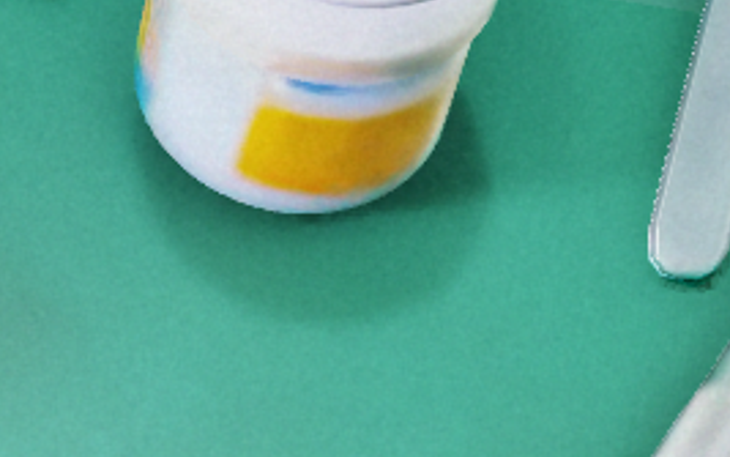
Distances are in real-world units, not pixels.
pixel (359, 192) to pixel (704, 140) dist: 3.3 cm.
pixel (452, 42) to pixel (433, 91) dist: 0.9 cm.
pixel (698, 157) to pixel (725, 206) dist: 0.5 cm.
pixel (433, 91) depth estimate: 38.1 cm.
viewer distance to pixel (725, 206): 39.6 cm.
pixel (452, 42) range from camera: 37.2 cm.
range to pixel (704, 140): 39.9 cm.
